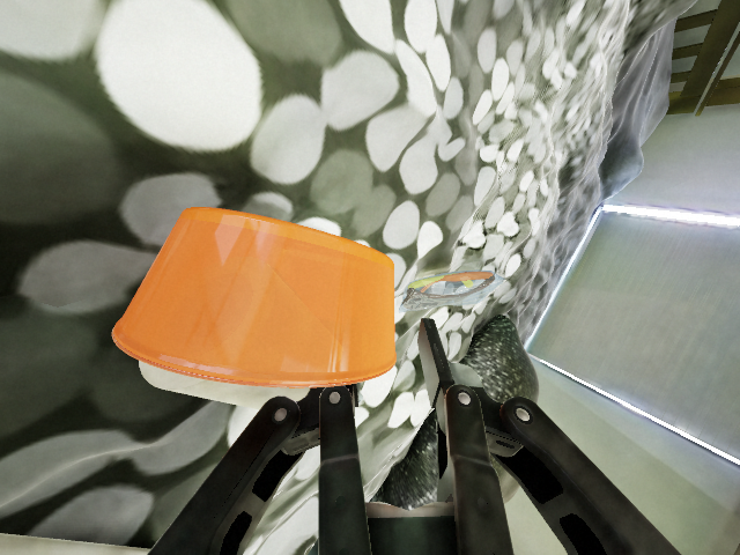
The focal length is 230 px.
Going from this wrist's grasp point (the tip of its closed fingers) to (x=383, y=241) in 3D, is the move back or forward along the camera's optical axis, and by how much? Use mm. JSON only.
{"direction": "forward", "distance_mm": 78}

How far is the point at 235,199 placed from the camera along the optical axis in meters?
0.12

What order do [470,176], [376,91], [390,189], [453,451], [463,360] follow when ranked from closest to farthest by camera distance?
[453,451], [376,91], [390,189], [470,176], [463,360]

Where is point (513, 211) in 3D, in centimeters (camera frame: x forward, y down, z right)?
(37.0, -10.5, 22.8)

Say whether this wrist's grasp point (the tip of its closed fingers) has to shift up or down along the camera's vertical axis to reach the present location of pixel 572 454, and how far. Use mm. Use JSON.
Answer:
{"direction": "down", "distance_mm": 26}

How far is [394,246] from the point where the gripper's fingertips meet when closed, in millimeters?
105

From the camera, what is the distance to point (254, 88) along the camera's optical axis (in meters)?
0.09

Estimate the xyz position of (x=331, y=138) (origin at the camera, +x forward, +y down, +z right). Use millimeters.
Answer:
(132, -79, -22)

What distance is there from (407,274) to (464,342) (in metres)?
0.28

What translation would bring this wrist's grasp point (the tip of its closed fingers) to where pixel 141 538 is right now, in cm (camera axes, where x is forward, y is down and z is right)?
(1.1, 12.9, -14.8)

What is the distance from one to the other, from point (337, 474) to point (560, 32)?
0.46m

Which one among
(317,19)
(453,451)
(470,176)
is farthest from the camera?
(470,176)

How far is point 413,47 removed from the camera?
145 millimetres

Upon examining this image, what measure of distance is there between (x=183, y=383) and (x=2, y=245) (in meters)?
0.08

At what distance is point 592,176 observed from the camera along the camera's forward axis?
65.1cm

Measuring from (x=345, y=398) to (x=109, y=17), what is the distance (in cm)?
13.6

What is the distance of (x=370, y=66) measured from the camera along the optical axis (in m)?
0.11

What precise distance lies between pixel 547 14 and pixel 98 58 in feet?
1.26

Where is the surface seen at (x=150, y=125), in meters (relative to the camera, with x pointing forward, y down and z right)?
(0.079, -0.051, -0.074)

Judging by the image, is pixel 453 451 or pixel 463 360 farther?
pixel 463 360

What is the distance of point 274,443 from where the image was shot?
0.242 ft

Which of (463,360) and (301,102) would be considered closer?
(301,102)

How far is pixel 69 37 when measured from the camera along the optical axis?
0.07 m

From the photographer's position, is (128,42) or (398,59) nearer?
(128,42)

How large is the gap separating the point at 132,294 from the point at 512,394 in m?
0.52

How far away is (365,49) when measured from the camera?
0.11 m

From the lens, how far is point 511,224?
372 millimetres
